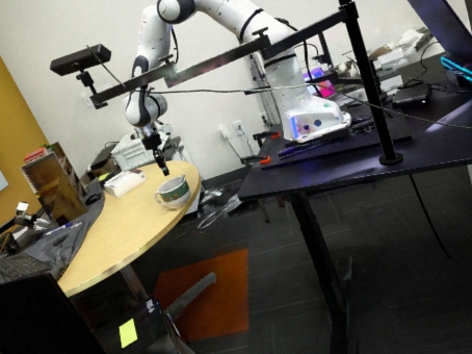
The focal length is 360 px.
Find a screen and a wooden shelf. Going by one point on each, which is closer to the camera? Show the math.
Screen: at (8, 324), depth: about 98.8 cm
Wooden shelf: at (55, 200), depth: about 174.1 cm
Comparison: 98.8 < 174.1
Closer: screen
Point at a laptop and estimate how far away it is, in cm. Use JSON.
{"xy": [464, 50], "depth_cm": 108.7}
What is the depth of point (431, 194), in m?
2.003
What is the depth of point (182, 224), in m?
2.879
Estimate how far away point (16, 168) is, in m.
2.863
